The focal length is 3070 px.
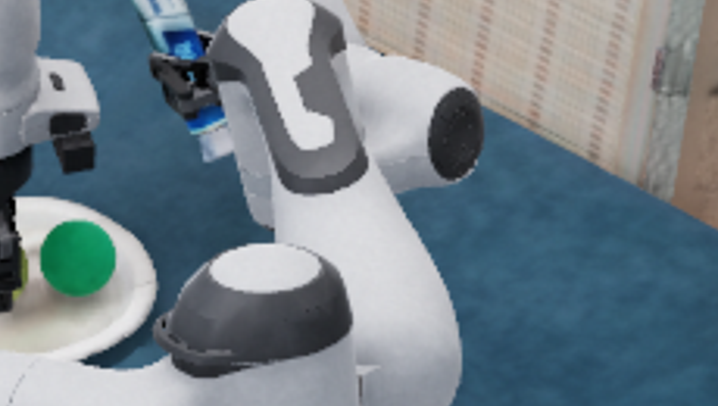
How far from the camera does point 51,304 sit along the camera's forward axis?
251.0cm

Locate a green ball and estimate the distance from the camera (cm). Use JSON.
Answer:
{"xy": [82, 273], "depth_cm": 248.0}

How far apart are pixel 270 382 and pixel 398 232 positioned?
225mm

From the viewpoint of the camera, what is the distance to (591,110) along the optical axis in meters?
2.681

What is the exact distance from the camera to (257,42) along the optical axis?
2171 mm

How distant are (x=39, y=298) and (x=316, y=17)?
1.481 ft

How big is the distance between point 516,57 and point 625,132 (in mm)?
122

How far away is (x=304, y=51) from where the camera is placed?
2.155 m

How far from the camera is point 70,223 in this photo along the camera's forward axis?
249.5 centimetres

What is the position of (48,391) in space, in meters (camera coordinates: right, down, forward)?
(-0.185, 0.113, 1.824)

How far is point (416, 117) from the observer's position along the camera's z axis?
222.7cm

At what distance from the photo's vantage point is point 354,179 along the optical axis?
204.0 cm

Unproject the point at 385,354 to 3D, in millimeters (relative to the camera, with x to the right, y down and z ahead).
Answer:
(16, 94, 1917)

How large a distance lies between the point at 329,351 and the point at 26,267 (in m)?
0.684

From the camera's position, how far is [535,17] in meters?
2.669
